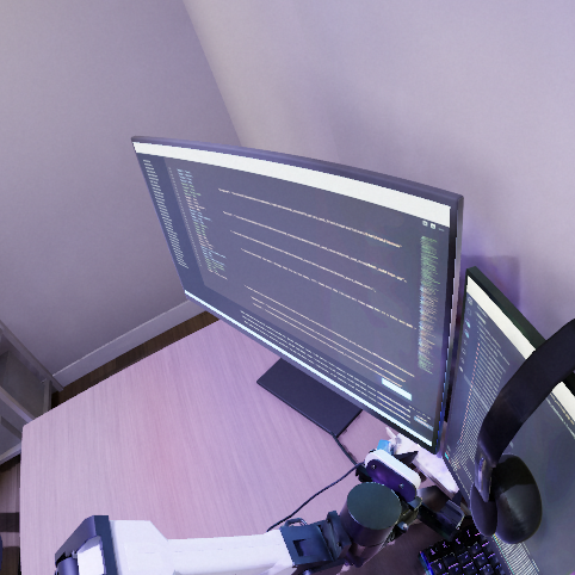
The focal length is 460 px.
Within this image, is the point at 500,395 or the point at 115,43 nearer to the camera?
the point at 500,395

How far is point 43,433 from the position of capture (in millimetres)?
991

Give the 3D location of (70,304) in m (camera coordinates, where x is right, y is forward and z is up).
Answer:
(-1.047, 2.082, -0.047)

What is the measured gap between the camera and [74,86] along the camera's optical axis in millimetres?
1588

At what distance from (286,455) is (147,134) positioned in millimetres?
1519

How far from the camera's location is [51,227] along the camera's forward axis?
6.083ft

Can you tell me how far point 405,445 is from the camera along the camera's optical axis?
2.207 feet

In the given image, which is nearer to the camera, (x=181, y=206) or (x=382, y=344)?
(x=382, y=344)

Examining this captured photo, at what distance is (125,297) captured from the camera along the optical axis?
85.68 inches

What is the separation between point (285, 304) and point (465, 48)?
0.42 metres

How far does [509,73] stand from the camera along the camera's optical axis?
0.31m

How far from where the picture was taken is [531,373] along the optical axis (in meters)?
0.27

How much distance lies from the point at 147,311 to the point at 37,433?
4.225ft

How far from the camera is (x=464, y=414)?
457 mm

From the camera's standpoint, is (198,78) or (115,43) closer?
(115,43)

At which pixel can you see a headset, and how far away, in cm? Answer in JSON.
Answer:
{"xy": [507, 513], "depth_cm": 31.4}

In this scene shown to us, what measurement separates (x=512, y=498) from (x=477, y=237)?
0.28 m

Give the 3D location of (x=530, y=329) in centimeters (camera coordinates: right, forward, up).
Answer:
(17.8, 30.6, -2.5)
